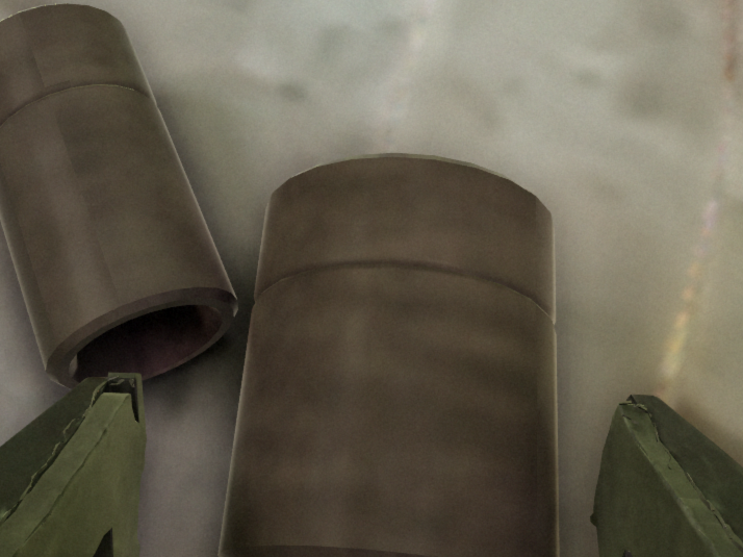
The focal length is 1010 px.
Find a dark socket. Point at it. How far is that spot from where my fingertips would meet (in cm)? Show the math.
Where the fingertips would meet: pixel (367, 438), depth ≈ 9.7 cm
Dark socket: pixel (99, 152), depth ≈ 11.2 cm
Ahead = object depth - fingertip depth = 11.2 - 9.7 = 1.5 cm
Right of the fingertips ≈ -2.9 cm
Down from the fingertips ≈ -2.7 cm
Straight-line distance = √(ahead² + right² + down²) = √(1.5² + (-2.9)² + (-2.7)²) = 4.2 cm
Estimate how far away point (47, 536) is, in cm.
6.9
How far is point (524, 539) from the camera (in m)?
0.086
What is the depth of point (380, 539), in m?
0.082
